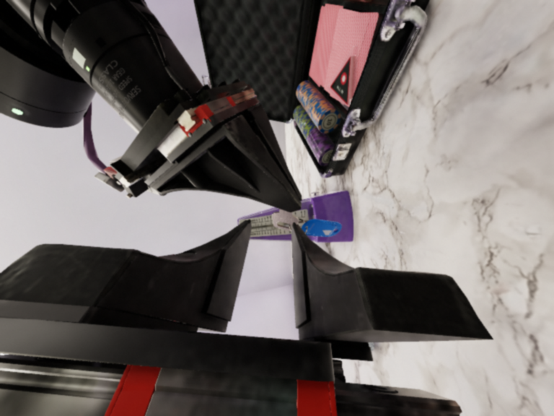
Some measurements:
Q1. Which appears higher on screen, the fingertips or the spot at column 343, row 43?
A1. the spot at column 343, row 43

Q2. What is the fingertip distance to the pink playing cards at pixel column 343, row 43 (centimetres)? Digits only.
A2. 25.3

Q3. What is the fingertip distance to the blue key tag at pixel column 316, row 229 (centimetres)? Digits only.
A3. 5.3

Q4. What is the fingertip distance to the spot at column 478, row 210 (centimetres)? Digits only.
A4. 16.4

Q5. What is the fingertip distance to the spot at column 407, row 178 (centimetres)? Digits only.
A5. 16.2

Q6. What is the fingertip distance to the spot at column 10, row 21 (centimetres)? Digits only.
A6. 18.8

